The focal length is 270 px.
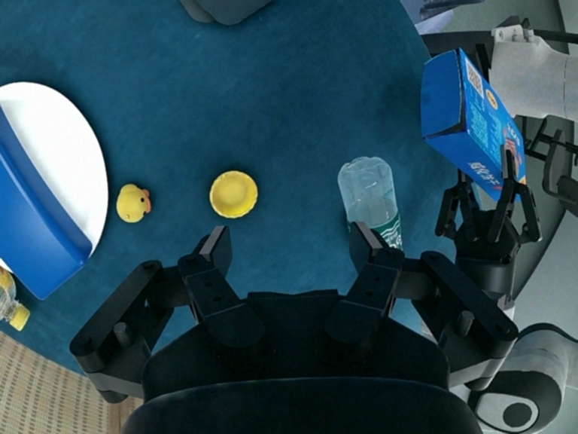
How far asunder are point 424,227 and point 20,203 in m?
0.531

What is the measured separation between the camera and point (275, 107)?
0.255 metres

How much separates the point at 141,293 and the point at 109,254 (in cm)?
21.3

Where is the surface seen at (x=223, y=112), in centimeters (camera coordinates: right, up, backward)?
(-6.2, 9.8, -23.8)

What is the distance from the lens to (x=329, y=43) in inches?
9.61

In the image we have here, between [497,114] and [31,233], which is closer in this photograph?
[31,233]

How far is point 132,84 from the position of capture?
0.638ft

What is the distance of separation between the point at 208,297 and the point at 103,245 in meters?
0.238

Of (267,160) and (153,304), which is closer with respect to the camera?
(153,304)

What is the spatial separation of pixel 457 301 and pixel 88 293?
348mm

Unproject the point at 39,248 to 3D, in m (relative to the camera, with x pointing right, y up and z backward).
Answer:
(-0.216, -0.027, -0.164)

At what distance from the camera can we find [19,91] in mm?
135

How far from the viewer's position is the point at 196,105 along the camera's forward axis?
226 mm

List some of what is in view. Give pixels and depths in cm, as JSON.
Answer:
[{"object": "blue cookie box", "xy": [446, 99], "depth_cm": 19.9}, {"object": "yellow rubber duck", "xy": [130, 202], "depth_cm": 21.2}, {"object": "small yellow cup", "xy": [238, 187], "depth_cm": 27.0}]

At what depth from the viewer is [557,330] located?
0.210 metres

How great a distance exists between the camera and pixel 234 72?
8.90 inches

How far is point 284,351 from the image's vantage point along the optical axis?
0.064 meters

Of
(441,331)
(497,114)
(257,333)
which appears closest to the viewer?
(257,333)
